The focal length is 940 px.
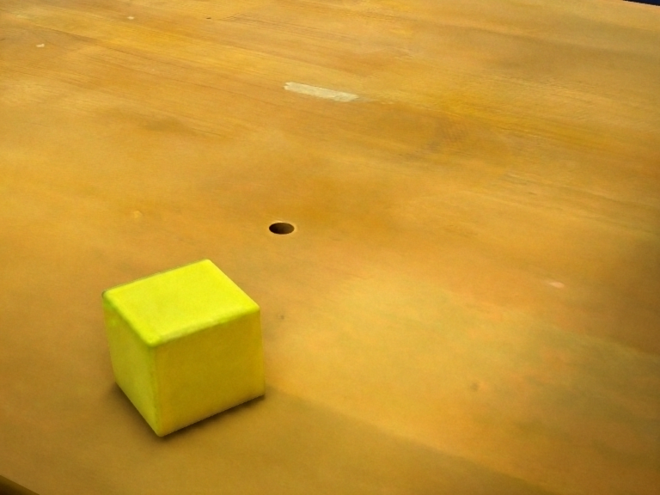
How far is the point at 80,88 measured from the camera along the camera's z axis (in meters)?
0.48

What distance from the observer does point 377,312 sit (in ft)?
1.01

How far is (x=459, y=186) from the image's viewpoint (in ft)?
1.30

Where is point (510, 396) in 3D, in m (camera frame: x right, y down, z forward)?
(0.052, 0.043, 0.270)

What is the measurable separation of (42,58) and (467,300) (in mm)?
317

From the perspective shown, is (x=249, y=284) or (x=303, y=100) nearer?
(x=249, y=284)

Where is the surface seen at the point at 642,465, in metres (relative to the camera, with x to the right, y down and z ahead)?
(0.082, 0.057, 0.247)

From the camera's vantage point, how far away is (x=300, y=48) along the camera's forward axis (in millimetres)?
559

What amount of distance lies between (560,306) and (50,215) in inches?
7.51

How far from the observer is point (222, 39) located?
0.57 meters

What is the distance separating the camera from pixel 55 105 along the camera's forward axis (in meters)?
0.46

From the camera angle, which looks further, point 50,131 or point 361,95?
point 361,95

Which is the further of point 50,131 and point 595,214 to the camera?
point 50,131

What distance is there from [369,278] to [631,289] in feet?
0.30

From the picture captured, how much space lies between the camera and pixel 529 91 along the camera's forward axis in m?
0.51

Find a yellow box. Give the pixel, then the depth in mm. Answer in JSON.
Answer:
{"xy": [210, 326], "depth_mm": 246}

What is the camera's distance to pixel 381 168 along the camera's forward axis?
16.11 inches

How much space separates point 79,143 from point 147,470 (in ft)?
0.72
